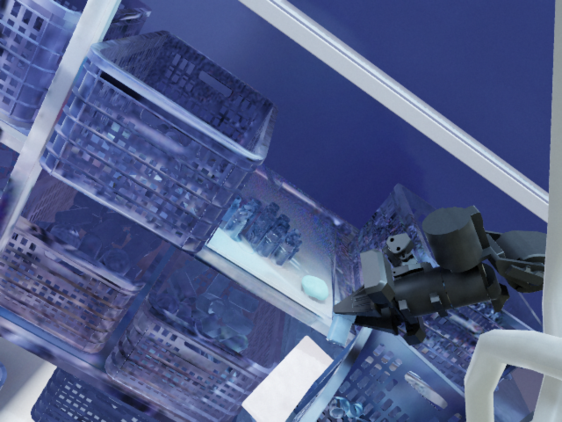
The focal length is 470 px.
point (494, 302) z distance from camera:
596 mm.
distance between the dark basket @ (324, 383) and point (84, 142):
549 mm.
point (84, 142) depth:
750 mm.
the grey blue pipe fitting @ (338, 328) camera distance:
651 mm.
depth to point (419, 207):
1257 mm.
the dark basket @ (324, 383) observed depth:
767 mm.
